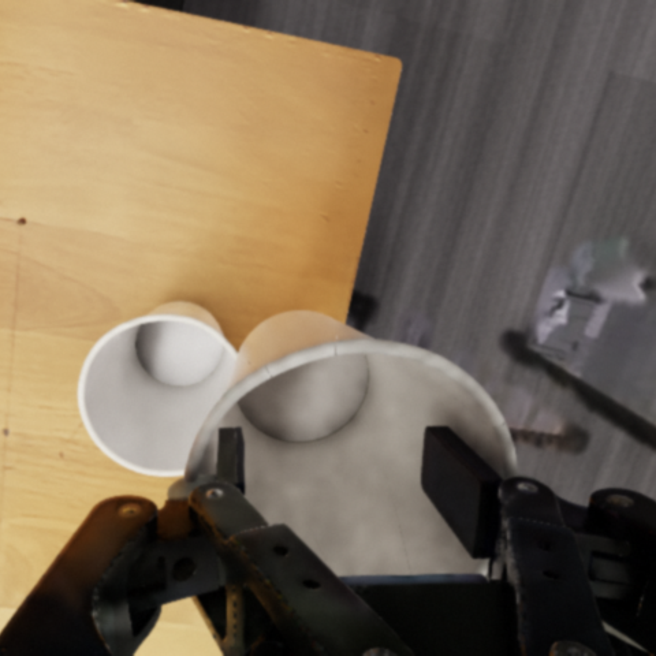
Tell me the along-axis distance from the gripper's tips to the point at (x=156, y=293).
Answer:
212 millimetres
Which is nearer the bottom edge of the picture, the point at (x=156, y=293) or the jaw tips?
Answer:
the jaw tips
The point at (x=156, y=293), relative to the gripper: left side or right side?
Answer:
left
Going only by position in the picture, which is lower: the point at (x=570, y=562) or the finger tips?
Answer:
the point at (x=570, y=562)
